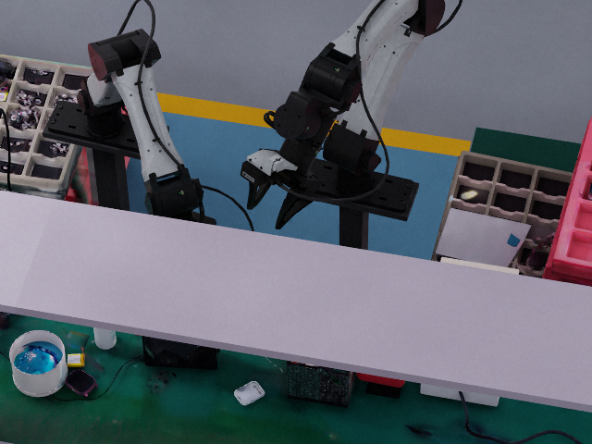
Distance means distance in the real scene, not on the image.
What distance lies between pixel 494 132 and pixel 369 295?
115.0 cm

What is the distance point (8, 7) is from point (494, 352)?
238.6 cm

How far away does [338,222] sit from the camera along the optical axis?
188.32 inches

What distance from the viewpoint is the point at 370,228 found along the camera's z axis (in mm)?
4773

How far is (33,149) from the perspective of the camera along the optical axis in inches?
164.39

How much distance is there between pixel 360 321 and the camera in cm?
316.2

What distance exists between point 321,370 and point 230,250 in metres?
0.369

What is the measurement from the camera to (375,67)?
371.2cm

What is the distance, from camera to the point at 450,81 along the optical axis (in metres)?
5.041

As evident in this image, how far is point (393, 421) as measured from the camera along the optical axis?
11.683 feet

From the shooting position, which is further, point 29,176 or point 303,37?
point 303,37

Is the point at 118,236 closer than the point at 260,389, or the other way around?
the point at 118,236

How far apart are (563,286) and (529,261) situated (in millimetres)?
836

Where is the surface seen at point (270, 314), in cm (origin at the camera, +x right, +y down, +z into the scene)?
(-3.6, 13.1, 317.2)

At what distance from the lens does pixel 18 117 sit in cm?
422.9

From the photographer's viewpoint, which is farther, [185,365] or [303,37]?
[303,37]

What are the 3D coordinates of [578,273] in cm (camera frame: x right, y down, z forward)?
(48.6, 8.8, 382.2)

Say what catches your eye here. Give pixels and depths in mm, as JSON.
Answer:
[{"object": "white container", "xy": [30, 357], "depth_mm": 3595}, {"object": "empty white watch case", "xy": [252, 389], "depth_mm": 3600}, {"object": "black mesh organiser", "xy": [314, 380], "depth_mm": 3540}]
